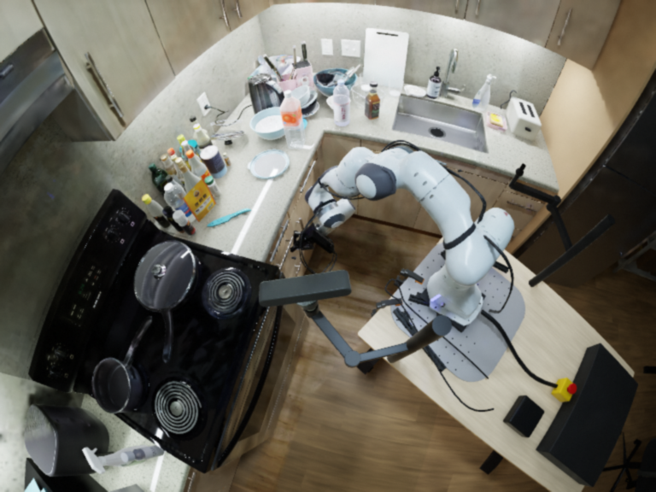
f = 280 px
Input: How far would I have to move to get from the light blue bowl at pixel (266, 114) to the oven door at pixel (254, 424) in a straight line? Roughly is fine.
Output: Approx. 59 inches.
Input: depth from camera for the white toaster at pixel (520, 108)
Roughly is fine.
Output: Approx. 49 inches.
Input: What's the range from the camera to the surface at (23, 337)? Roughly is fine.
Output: Approx. 20 inches.
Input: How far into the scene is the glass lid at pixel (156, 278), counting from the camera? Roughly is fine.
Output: Approx. 34 inches.
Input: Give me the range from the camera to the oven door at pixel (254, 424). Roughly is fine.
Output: Approx. 40 inches.
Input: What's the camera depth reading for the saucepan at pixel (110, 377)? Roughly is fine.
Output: Approx. 30 inches.
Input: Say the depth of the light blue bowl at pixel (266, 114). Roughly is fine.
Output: Approx. 53 inches.
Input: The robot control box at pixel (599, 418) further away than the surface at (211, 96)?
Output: No.
